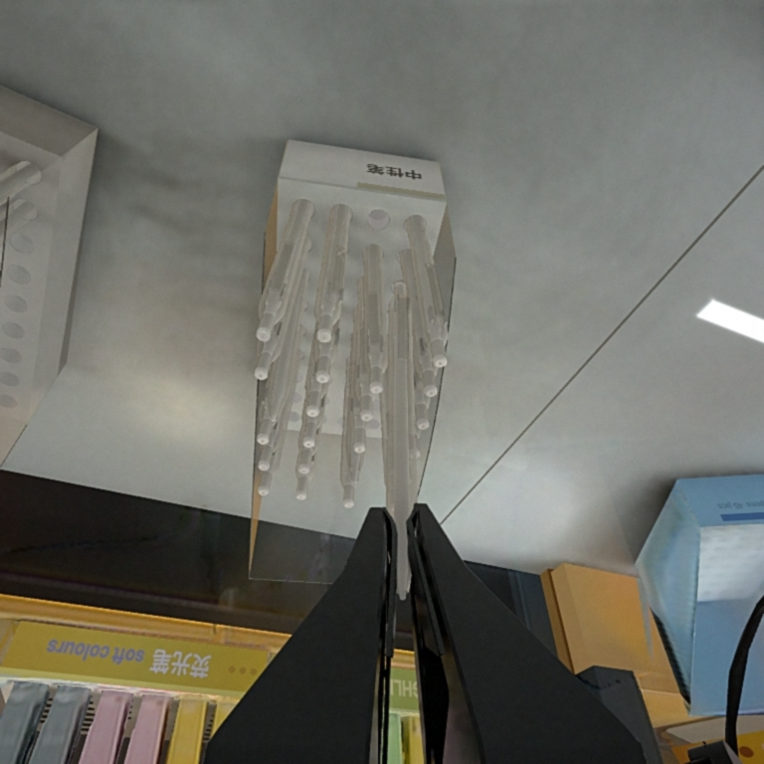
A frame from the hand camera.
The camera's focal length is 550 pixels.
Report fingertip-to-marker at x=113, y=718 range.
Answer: 0.339 m.
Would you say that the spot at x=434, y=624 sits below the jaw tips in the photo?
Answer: Yes.
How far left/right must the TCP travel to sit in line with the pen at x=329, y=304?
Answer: 0.023 m left.
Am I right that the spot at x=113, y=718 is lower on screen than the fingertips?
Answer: Yes.
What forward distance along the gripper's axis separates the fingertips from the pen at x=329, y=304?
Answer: 0.066 m.
